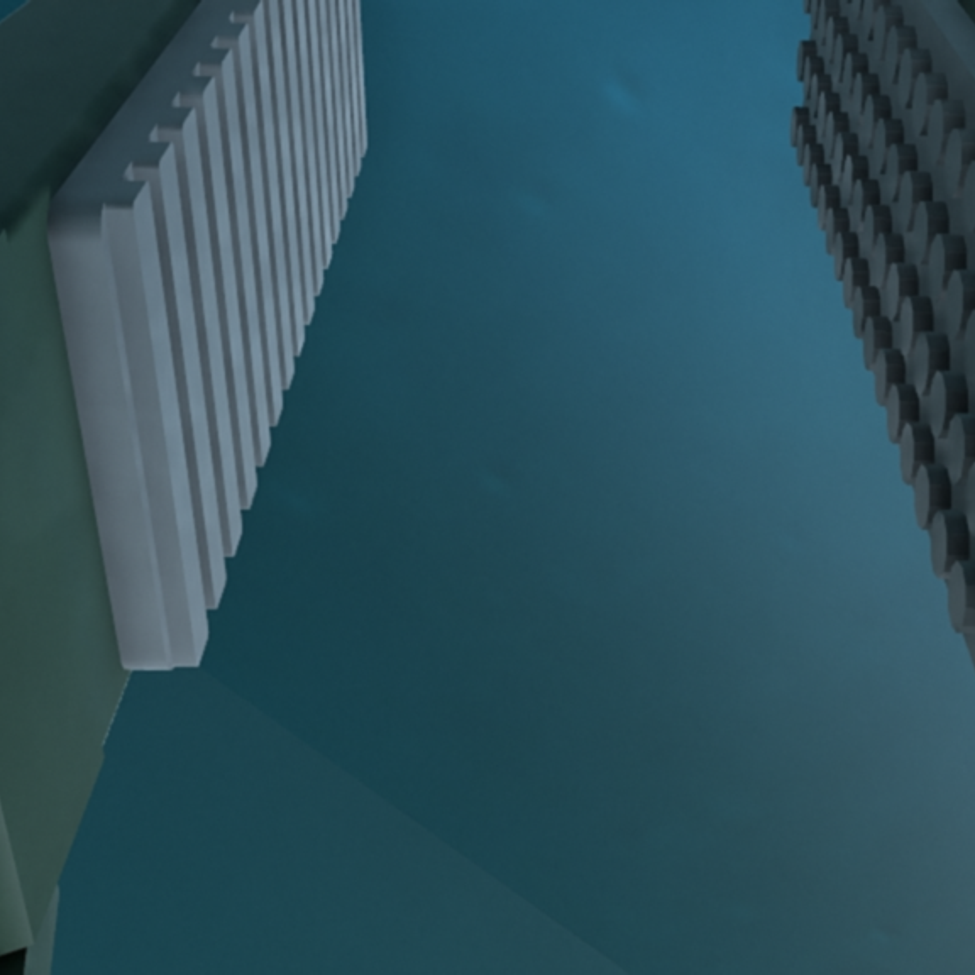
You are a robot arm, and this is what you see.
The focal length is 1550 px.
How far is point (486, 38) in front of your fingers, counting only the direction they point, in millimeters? Something like 42mm.
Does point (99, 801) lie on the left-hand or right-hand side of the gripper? left
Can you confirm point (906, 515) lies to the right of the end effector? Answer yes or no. Yes.
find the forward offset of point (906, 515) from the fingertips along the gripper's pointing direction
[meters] Roughly 0.051m.
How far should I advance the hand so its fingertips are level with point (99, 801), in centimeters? 3.6cm from the fingertips.
